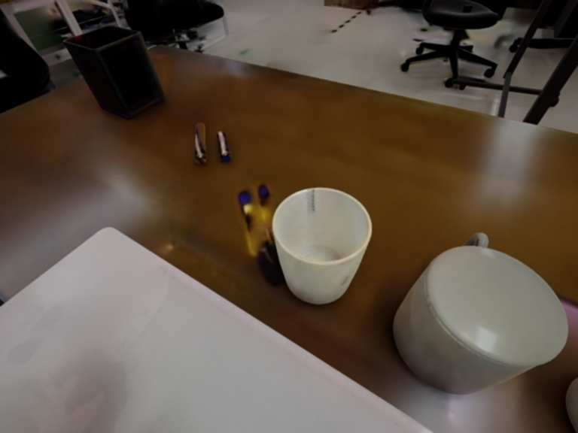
Would the black box go between two walls 16 cm apart? Reply YES or NO.
YES

Please tell me how long the off-white cup near (337, 234) is. Report lengths in centimetres.
10.7 cm, roughly.

How wide is the off-white cup near (337, 234), so I know how far to open the claw (centimetres)?
About 7.6 cm, judging by the image.

